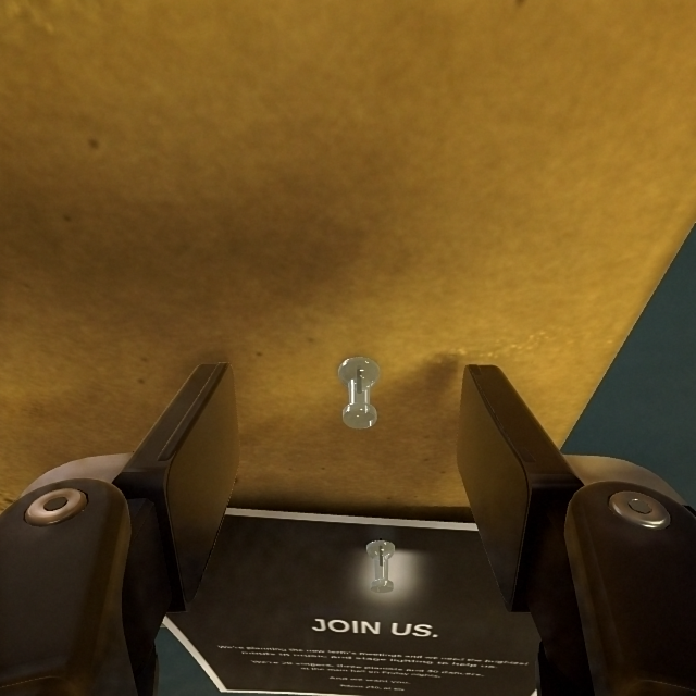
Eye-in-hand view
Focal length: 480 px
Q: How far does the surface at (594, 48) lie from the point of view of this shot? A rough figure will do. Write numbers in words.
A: six centimetres
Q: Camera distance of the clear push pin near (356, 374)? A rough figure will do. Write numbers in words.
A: ten centimetres
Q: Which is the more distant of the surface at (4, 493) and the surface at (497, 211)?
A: the surface at (4, 493)
